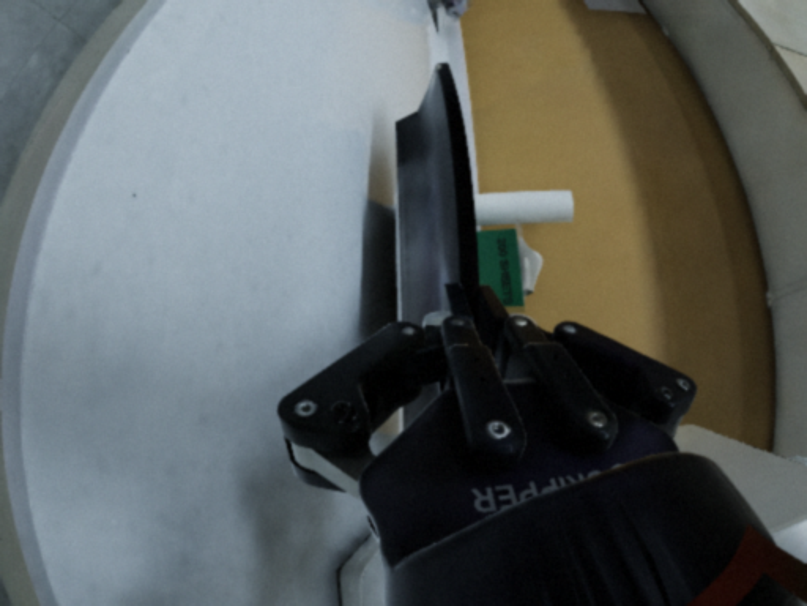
### Give the depth of the white roll near [539, 202] relative to the camera. Give it in centimetres.
52.9

### Would the gripper have to move left or right to meet the white roll near [539, 202]?
right

